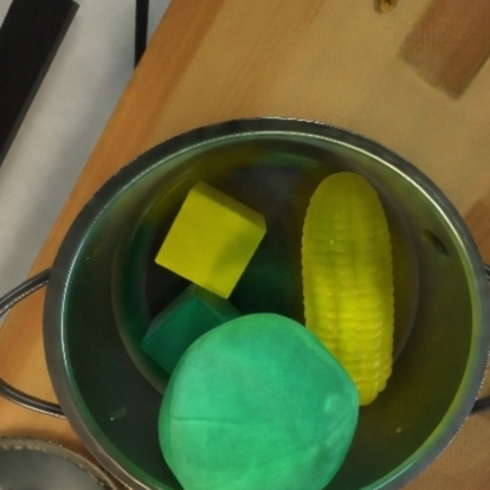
The yellow corn at pixel (336, 234) lies at a distance from the light stand at pixel (140, 37) of about 0.566 m.
The estimated depth of the yellow block at pixel (221, 249) from the camera is 0.165 m.
Measured across, the yellow block at pixel (221, 249) comes to 0.029 m.
